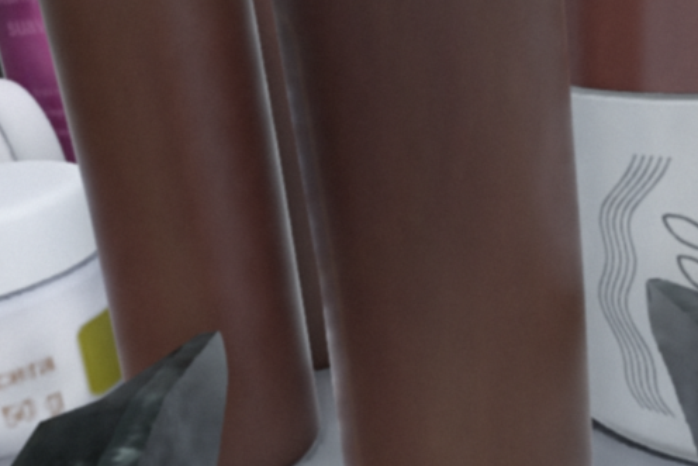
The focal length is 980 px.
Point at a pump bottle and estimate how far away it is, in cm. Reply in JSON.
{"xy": [379, 21], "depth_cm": 10.2}
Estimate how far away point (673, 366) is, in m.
0.127
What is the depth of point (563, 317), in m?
0.119
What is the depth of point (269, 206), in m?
0.172
